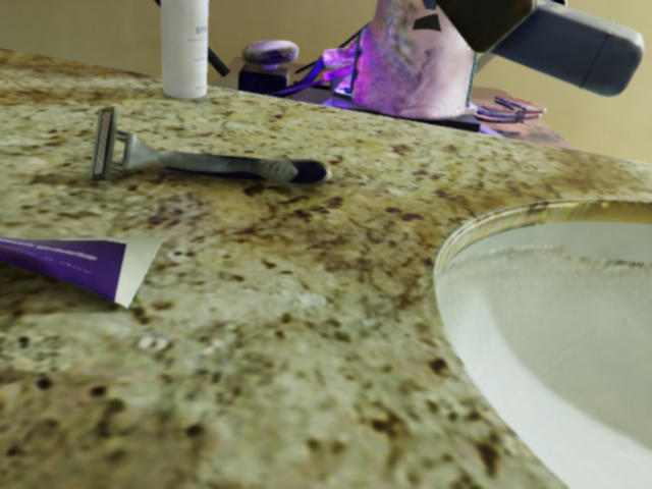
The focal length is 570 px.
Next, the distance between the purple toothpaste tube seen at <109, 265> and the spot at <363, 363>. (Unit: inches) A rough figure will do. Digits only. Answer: 4
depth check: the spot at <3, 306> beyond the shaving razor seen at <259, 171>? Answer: no
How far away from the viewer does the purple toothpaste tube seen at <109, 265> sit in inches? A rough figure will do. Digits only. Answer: 9
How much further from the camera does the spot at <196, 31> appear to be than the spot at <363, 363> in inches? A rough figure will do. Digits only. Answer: 10
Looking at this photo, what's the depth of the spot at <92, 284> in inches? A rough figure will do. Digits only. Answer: 8
